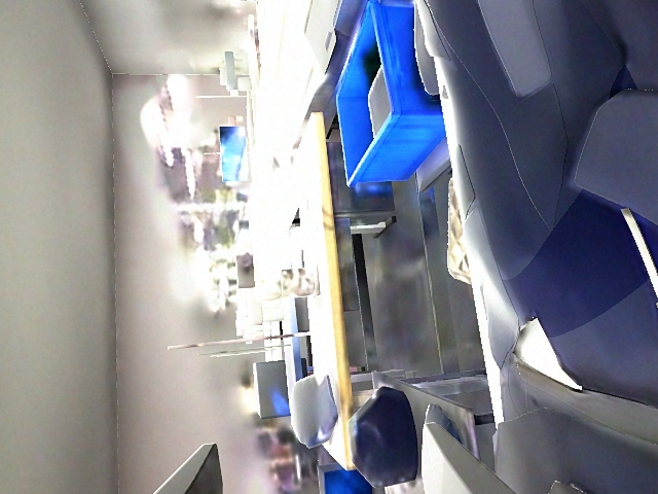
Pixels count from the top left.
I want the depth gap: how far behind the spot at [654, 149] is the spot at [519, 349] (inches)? About 10.6 inches.
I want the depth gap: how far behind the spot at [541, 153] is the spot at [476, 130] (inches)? About 2.8 inches.
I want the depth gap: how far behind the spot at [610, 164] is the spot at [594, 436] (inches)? About 4.2 inches.
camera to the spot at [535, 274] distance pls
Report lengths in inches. About 18.2 inches.
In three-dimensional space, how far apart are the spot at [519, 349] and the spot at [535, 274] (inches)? About 7.0 inches.
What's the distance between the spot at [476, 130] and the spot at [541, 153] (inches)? About 3.4 inches.
